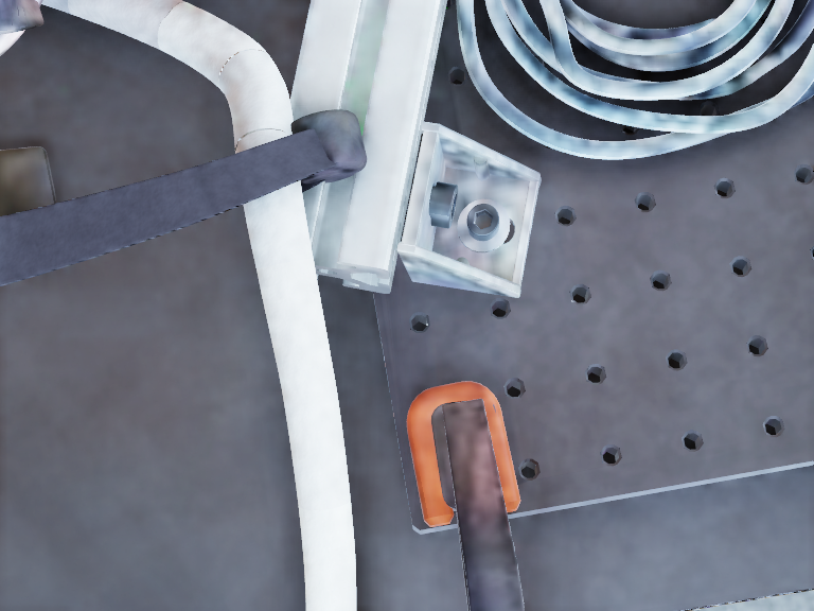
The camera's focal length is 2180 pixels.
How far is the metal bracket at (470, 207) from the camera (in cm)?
65.3
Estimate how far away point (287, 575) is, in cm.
67.2
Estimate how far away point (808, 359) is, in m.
0.670
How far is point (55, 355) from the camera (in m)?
0.687
